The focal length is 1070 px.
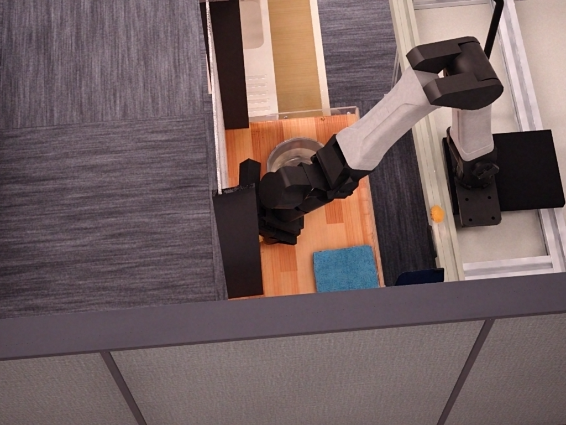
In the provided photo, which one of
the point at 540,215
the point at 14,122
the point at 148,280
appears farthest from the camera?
the point at 14,122

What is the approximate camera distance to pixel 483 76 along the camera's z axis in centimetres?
154.1

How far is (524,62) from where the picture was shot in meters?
2.06

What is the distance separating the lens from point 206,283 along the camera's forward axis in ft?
7.97

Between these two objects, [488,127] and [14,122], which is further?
[14,122]

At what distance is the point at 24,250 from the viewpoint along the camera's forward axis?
8.099 ft

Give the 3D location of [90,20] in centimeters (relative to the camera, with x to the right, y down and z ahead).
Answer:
(-49.2, -48.9, 274.0)

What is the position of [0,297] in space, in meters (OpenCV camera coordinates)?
(-0.638, 0.193, 2.420)

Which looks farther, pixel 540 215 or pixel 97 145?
pixel 97 145

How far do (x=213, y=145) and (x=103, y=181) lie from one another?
0.28 meters

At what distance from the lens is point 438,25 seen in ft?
7.05

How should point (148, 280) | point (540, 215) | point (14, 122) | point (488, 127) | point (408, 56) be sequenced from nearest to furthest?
point (408, 56) → point (488, 127) → point (540, 215) → point (148, 280) → point (14, 122)

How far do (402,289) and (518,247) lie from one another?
0.41 m

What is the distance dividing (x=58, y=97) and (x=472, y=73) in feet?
4.54

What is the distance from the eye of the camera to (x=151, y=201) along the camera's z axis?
251.8 centimetres

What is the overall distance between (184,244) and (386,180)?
1.631 ft

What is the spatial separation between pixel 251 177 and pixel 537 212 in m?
0.57

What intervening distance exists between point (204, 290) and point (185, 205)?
0.22 m

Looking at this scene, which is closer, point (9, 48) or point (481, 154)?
point (481, 154)

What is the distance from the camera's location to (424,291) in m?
1.61

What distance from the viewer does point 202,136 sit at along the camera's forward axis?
102.02 inches

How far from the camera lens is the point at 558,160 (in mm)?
2014

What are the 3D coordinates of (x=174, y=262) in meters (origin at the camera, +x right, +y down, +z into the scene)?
(-0.248, 0.114, 2.451)
